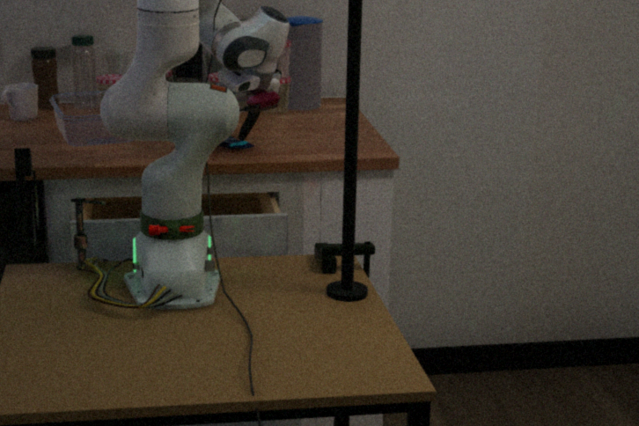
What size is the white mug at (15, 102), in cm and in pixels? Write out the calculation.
True size ≈ 8.9 cm
Edge pixels: (3, 102), (37, 102)
Apparent size = 37 - 3 = 34 px
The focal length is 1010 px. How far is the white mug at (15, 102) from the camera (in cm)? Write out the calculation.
Depth = focal length · true size / apparent size = 1010 · 8.9 / 34 = 264.4 cm
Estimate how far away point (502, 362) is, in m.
3.295
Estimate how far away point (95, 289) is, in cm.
188.2
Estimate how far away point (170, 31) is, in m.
1.774
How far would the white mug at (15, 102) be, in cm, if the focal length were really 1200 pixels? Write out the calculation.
Depth = focal length · true size / apparent size = 1200 · 8.9 / 34 = 314.1 cm
